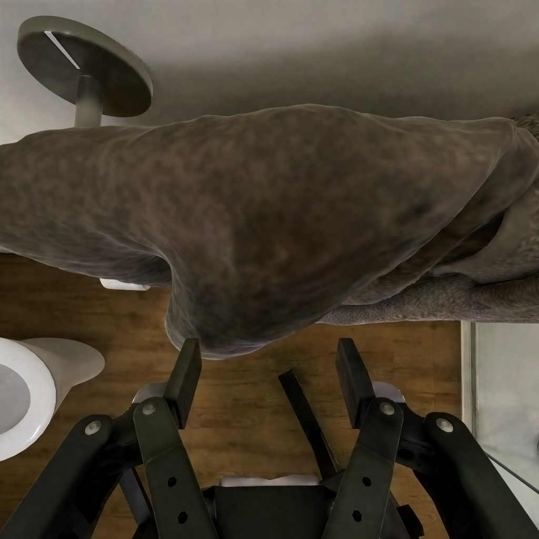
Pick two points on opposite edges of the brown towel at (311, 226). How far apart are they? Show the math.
Actual size ~ 21.2 cm
Edge pixels: (22, 255), (506, 207)
Size in pixels = sqrt((506 - 22)**2 + (255 - 207)**2) = 486 px
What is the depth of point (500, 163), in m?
0.090
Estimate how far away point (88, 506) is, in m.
0.093
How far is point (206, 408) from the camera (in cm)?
119.7
